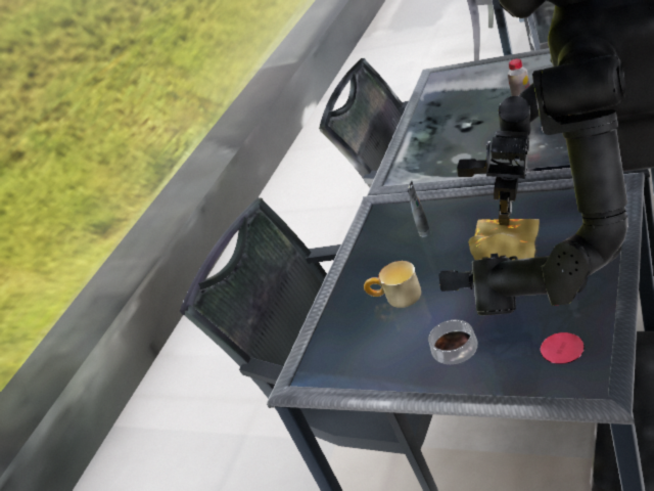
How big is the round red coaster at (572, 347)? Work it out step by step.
True span ≈ 9.1 cm
Edges: (540, 348), (584, 348)
Span in pixels = 584 − 540 = 44 px
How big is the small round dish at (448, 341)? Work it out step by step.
True span ≈ 10.8 cm
Edges: (430, 349), (475, 334)
Span in pixels = √((475 − 430)² + (349 − 334)²) = 47 px
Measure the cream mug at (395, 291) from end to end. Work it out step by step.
True span ≈ 11.3 cm
Edges: (384, 268), (404, 307)
Span in pixels = √((404 − 384)² + (307 − 268)²) = 44 px
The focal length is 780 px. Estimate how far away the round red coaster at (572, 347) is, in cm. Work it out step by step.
Distance from the camera = focal length × true span / span in pixels = 780 × 9.1 / 44 = 161.3 cm
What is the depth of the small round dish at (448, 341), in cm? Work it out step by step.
Distance from the camera = focal length × true span / span in pixels = 780 × 10.8 / 47 = 179.2 cm
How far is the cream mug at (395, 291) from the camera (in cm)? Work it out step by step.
Distance from the camera = focal length × true span / span in pixels = 780 × 11.3 / 44 = 200.3 cm
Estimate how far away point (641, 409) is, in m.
2.104
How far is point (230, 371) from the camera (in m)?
3.106
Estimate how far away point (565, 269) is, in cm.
140.6
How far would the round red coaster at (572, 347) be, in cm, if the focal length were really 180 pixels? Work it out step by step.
Distance from the camera = focal length × true span / span in pixels = 180 × 9.1 / 44 = 37.2 cm
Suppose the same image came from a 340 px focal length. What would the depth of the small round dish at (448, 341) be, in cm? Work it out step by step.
Distance from the camera = focal length × true span / span in pixels = 340 × 10.8 / 47 = 78.1 cm
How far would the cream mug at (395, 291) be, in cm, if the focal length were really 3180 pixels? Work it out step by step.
Distance from the camera = focal length × true span / span in pixels = 3180 × 11.3 / 44 = 816.7 cm
